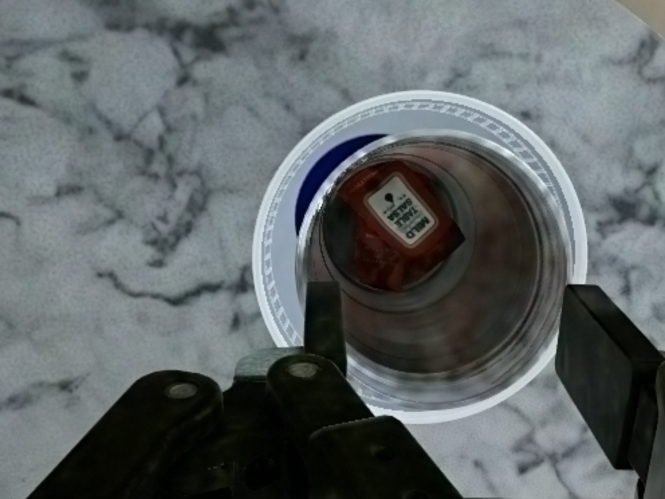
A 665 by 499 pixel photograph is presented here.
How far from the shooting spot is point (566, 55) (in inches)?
15.75

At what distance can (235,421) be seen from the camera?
0.391ft

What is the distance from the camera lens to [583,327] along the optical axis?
15.5 centimetres

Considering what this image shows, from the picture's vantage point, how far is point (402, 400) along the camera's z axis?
27.7 cm

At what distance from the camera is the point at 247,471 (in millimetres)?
123

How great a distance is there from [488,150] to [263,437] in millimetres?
179

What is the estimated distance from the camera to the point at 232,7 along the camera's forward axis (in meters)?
0.387

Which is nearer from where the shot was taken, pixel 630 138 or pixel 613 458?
pixel 613 458

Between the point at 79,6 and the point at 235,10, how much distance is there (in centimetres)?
7.6

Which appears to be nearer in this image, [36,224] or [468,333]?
[468,333]

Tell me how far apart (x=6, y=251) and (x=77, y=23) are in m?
0.121

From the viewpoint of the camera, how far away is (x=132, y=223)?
0.401m

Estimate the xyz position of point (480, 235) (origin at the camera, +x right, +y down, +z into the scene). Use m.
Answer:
(0.067, -0.006, 0.358)

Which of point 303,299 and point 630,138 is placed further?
point 630,138

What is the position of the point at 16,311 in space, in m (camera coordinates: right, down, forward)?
(-0.163, 0.032, 0.405)

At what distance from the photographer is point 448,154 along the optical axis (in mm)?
312
